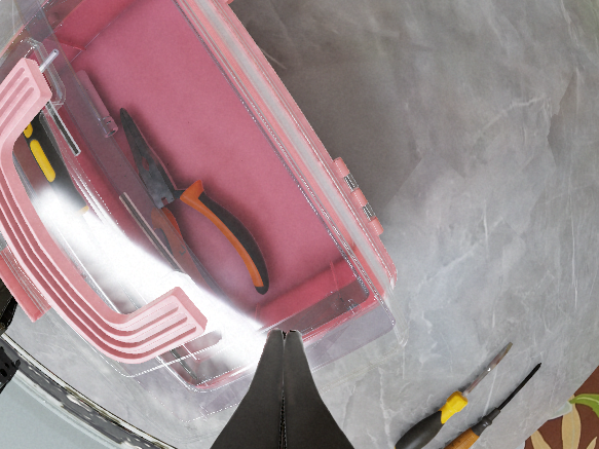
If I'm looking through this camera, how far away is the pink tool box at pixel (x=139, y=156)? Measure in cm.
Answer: Around 10.0 centimetres.
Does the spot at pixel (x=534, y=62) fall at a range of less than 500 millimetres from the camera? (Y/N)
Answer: Y
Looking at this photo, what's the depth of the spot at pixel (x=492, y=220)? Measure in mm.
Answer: It's roughly 246 millimetres from the lens.
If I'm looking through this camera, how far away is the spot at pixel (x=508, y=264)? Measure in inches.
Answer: 10.2 inches or so.
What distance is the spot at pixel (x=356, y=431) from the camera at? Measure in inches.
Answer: The camera is 12.4 inches from the spot at pixel (x=356, y=431).
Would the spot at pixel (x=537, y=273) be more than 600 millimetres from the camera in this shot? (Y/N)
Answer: N
